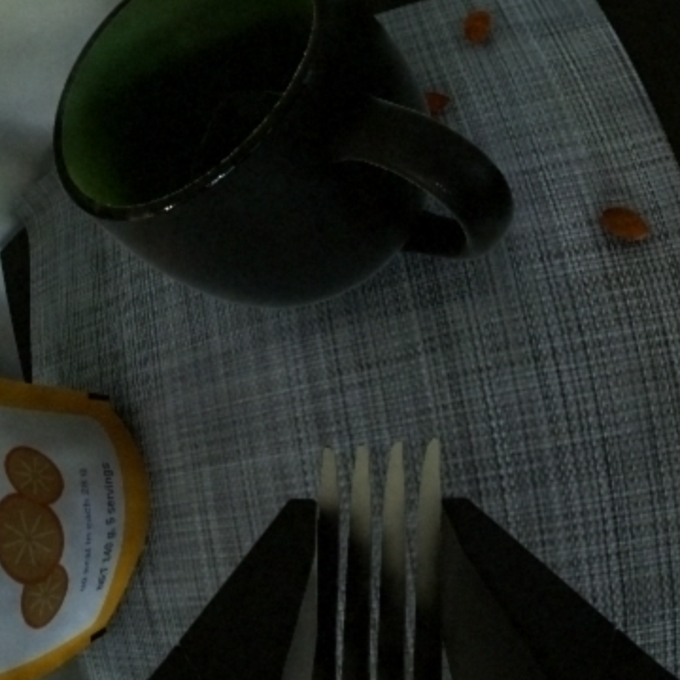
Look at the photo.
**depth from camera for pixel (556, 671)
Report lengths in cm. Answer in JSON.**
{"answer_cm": 4.1}

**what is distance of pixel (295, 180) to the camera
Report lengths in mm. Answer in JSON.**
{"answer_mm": 122}

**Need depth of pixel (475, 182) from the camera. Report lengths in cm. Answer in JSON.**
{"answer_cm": 11.2}

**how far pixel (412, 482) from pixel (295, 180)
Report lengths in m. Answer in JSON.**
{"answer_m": 0.121}

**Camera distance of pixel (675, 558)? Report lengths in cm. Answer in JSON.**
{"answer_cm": 15.8}

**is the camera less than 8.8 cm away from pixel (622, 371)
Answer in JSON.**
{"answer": false}

